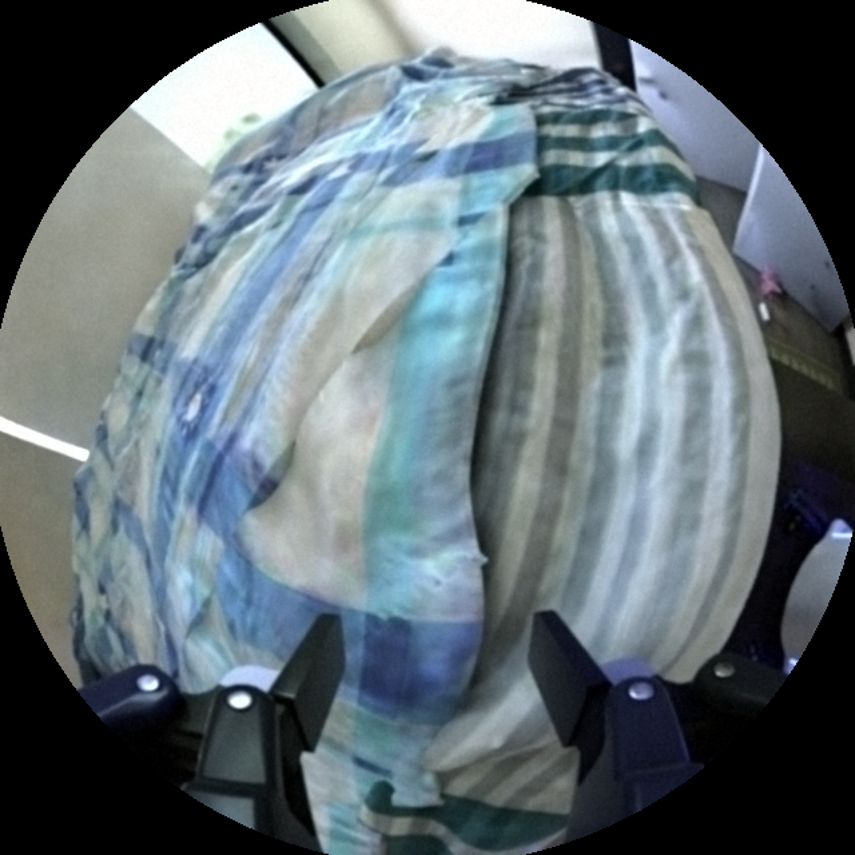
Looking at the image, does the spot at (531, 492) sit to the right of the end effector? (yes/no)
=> yes
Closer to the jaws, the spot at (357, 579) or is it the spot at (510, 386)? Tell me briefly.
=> The spot at (357, 579) sits closer.
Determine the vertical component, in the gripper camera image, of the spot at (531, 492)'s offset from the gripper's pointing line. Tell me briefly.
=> That's 4.1 cm up, gripper frame.
